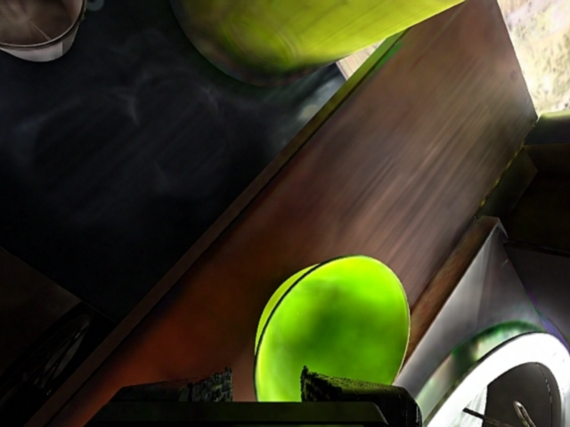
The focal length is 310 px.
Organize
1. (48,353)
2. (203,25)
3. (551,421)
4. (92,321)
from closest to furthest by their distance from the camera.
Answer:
(203,25) → (551,421) → (92,321) → (48,353)

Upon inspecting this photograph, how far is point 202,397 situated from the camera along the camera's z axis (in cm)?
9.5

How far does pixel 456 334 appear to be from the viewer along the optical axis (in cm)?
32.1

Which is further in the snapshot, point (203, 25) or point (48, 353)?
point (48, 353)

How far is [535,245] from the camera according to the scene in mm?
319

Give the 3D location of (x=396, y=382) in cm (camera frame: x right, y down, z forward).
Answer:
(10.1, 15.3, 28.5)

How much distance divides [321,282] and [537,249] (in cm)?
23.9

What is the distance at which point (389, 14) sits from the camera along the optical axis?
0.614 ft

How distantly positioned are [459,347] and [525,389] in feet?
0.849

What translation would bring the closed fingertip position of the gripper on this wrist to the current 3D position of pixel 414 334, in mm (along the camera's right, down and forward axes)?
(129, 29, 143)

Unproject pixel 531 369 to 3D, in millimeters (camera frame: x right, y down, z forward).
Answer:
(336, 214, 437)

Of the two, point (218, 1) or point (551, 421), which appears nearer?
point (218, 1)

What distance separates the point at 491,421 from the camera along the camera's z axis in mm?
388

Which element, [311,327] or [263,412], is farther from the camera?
[311,327]

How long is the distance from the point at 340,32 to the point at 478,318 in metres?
0.314

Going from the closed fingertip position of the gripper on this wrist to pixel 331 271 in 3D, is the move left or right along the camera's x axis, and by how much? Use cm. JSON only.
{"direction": "right", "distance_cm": 4.2}

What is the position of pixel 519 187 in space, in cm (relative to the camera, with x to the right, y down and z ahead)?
(27.4, -3.1, 37.3)

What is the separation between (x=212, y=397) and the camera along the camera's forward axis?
0.109 meters

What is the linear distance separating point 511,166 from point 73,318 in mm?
985

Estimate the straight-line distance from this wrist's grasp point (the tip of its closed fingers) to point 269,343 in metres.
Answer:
0.066

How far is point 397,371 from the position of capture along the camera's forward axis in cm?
22.4

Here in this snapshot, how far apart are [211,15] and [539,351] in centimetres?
48.0

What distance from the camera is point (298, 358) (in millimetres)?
234

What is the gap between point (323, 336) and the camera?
0.246 m

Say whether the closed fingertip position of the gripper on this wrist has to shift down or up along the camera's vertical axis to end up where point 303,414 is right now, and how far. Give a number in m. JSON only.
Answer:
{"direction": "up", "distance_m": 0.037}

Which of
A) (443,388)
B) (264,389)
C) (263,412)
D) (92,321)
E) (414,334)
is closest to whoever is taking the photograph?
(263,412)

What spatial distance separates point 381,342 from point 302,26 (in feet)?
0.758
